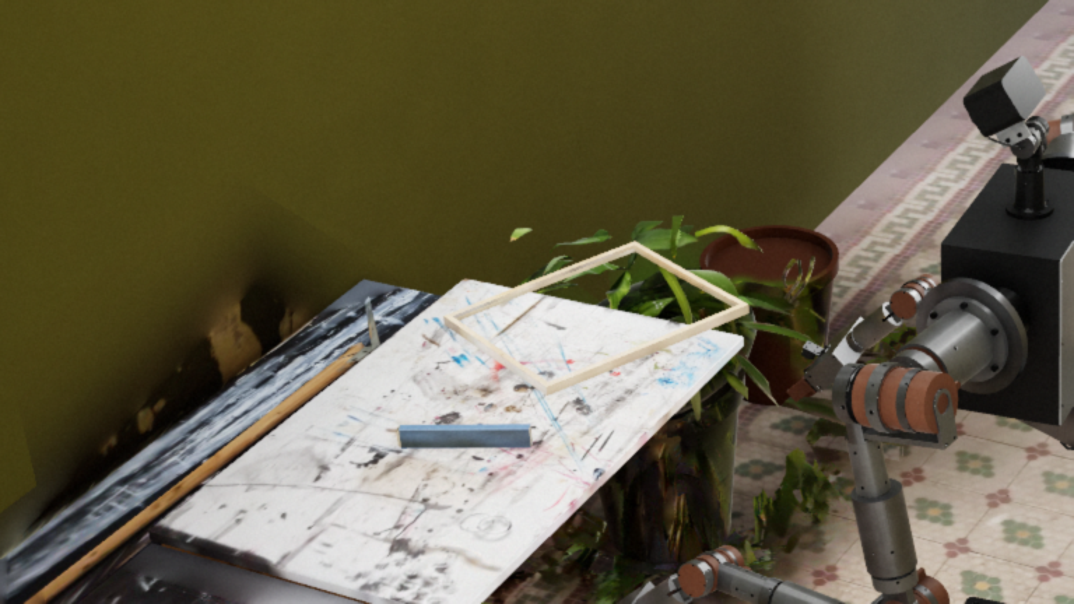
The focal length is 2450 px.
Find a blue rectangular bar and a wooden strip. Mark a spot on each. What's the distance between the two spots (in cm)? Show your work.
Blue rectangular bar: pixel (456, 436), depth ≈ 403.1 cm
Wooden strip: pixel (115, 545), depth ≈ 389.0 cm
Difference across the image ≈ 56.3 cm
Depth difference = 403.1 − 389.0 = 14.1 cm
Total distance = √(difference across the image² + depth difference²) = √(56.3² + 14.1²) = 58.0 cm
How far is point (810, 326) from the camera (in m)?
5.56
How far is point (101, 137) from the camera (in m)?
3.96
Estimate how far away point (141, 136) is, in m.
4.05
